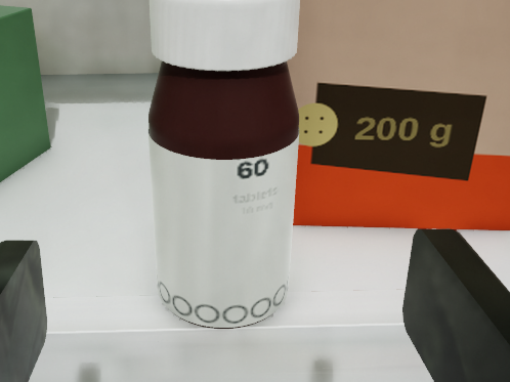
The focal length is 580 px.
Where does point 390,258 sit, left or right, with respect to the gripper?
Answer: Right
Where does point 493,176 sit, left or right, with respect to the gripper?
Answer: Right
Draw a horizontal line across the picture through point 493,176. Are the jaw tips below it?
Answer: Yes
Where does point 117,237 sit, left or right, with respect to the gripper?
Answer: Left
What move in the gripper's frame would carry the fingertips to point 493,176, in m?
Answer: Right by 0.116 m, down by 0.026 m, forward by 0.120 m
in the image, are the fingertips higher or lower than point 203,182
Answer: Lower
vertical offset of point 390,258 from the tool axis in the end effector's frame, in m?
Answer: Down by 0.056 m
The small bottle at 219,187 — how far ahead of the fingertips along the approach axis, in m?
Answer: 0.056 m
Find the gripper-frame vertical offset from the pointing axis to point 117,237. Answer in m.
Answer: Down by 0.055 m
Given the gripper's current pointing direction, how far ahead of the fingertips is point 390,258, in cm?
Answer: 10.4 cm
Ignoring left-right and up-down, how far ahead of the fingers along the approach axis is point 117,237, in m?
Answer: 0.121 m
